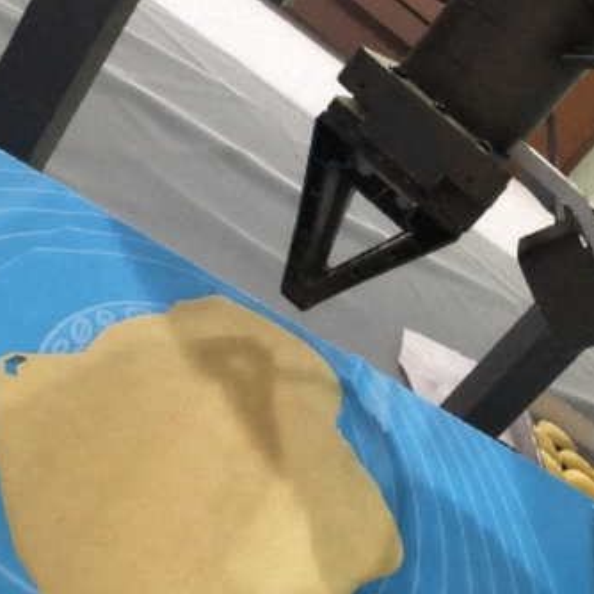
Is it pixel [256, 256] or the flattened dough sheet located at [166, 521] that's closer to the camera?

the flattened dough sheet located at [166, 521]

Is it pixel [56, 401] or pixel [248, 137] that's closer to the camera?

pixel [56, 401]

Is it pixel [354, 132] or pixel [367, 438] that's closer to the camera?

pixel [354, 132]

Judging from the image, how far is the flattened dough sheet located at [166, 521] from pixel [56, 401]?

5 cm

